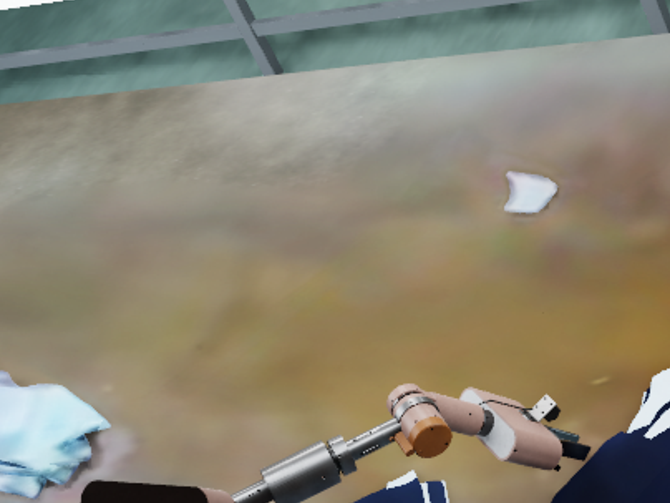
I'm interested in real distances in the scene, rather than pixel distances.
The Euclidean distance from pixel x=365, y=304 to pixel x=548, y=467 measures 0.68 metres.
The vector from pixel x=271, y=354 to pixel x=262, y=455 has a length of 0.24 metres.
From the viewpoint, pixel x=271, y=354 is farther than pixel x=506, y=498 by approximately 0.48 metres.
